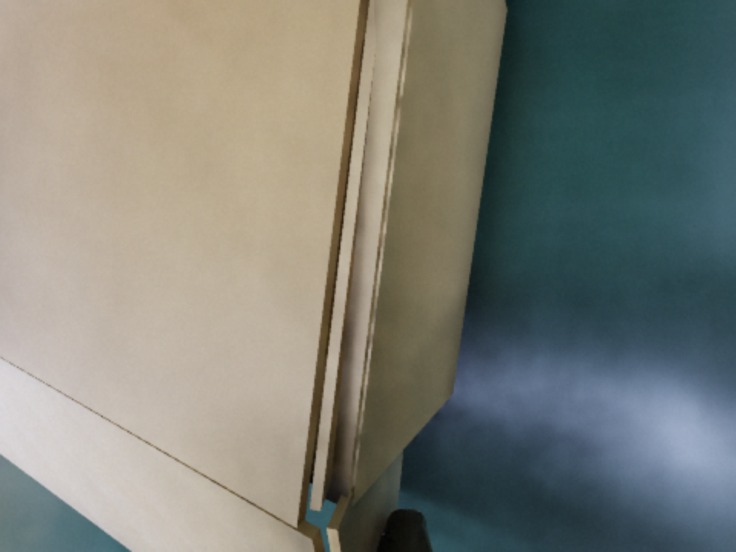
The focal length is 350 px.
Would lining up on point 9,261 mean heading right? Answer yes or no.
no
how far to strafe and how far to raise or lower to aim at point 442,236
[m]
right 0.008 m and up 0.069 m
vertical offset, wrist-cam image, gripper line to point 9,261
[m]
up 0.058 m
